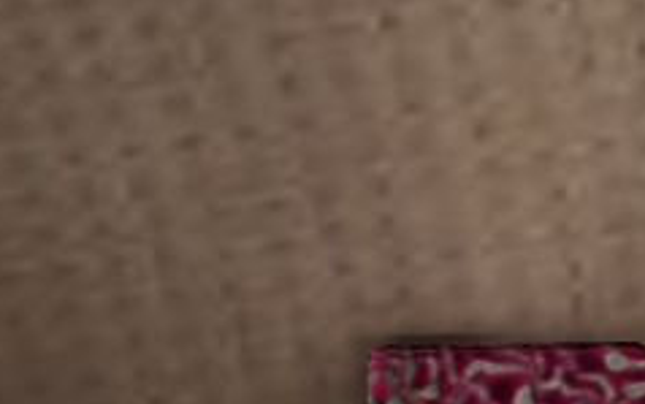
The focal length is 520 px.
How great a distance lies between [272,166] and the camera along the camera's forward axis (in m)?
0.111

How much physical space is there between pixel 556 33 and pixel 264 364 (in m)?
0.091

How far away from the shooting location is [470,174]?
3.95 inches

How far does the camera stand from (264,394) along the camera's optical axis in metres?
0.118

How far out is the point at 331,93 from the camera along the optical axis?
0.346ft

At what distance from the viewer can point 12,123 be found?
12.3 centimetres

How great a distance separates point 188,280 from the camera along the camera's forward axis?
119 millimetres

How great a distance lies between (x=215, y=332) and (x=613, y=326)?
8.4 cm

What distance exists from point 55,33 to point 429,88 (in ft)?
0.244

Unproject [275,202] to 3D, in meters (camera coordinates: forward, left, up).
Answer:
(0.112, 0.008, 0.000)

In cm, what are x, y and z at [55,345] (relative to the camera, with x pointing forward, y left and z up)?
(12.8, 5.2, -3.0)

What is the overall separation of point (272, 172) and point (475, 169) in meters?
0.041

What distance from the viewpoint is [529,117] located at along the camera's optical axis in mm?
96

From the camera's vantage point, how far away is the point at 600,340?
97mm

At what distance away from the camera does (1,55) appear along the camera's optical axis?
122mm

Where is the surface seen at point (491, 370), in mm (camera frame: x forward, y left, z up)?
(98, -34, -34)
